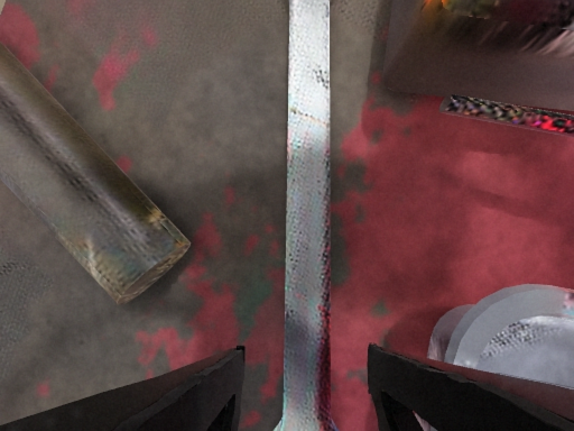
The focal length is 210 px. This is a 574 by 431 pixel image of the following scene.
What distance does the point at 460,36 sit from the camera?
0.075 m

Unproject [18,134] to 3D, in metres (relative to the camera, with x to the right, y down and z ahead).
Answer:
(-0.118, -0.036, 0.091)

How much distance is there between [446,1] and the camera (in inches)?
2.72

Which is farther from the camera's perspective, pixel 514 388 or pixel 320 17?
pixel 320 17

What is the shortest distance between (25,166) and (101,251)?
50mm

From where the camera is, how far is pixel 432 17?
0.073 m

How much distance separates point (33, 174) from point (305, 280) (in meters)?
0.132

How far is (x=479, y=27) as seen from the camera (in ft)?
0.236

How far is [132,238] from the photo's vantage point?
9.2 cm

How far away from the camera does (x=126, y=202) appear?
9.7 cm

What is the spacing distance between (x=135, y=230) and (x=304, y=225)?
0.080 metres

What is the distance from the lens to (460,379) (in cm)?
3.4

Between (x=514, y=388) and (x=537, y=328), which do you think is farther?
(x=537, y=328)

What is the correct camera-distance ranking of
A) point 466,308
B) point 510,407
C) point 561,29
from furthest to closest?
1. point 466,308
2. point 561,29
3. point 510,407

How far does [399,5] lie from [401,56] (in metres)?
0.030

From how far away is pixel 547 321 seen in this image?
0.111 meters

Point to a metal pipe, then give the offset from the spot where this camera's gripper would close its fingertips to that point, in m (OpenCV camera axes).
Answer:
(126, 247), offset (-0.076, -0.038, 0.019)

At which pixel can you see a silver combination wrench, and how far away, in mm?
(307, 262), 110 mm

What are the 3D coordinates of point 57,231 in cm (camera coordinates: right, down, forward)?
(-10.0, 0.7, 9.0)
